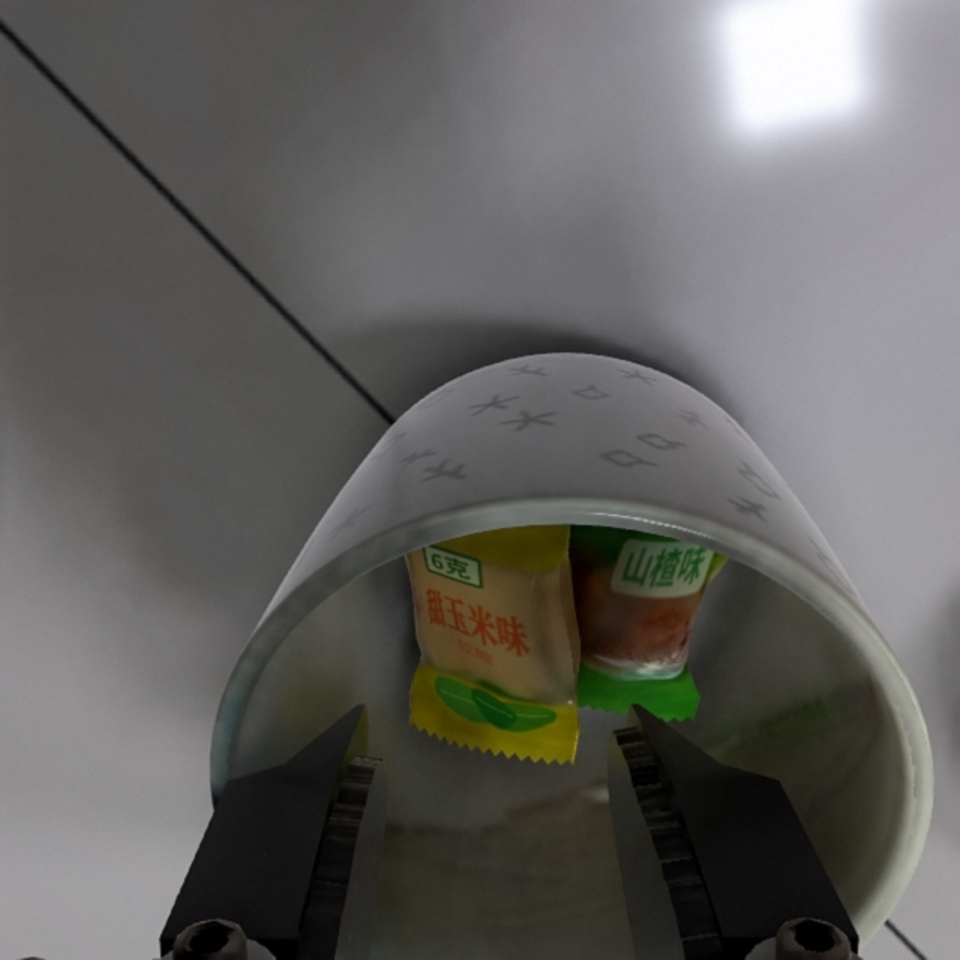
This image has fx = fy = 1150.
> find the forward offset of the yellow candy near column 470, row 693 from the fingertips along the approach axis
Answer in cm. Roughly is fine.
Approximately 2 cm
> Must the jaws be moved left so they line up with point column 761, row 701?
No
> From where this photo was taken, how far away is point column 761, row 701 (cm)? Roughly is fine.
Approximately 17 cm
